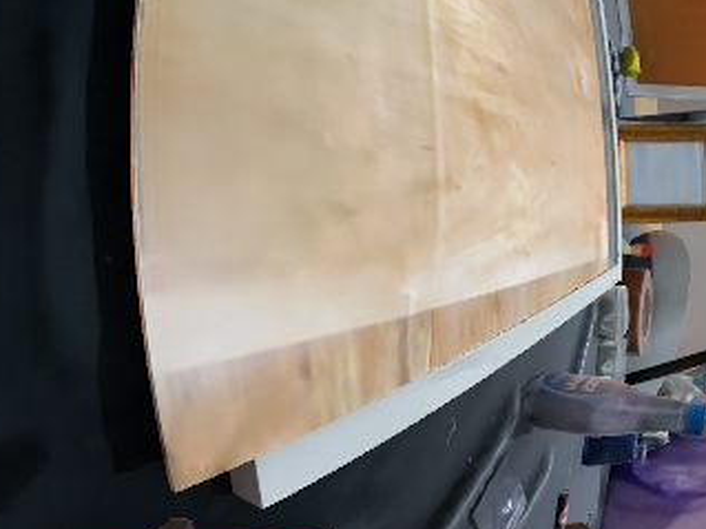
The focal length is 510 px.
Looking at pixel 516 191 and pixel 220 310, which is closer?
pixel 220 310

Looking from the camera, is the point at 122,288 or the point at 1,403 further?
the point at 122,288

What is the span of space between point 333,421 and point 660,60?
0.911 metres

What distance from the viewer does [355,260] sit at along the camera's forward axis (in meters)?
0.219

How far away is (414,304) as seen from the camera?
25.5 centimetres

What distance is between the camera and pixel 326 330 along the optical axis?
0.207 meters

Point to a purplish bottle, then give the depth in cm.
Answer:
[558, 395], 40.6 cm

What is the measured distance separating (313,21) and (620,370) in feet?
2.102

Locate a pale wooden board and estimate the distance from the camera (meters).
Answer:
(406,1), 0.242 meters

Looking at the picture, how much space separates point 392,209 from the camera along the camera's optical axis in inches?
9.40

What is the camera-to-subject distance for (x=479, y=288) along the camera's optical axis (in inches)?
12.16

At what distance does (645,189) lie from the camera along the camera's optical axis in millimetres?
641

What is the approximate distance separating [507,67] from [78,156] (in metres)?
0.300

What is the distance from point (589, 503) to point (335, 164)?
741 mm

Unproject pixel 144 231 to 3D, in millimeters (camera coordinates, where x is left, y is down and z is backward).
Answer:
(62, -9, -145)

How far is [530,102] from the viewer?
1.224 ft

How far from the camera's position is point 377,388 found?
0.234 metres

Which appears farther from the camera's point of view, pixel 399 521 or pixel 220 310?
pixel 399 521

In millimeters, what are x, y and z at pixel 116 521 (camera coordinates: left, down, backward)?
(88, 94, -159)
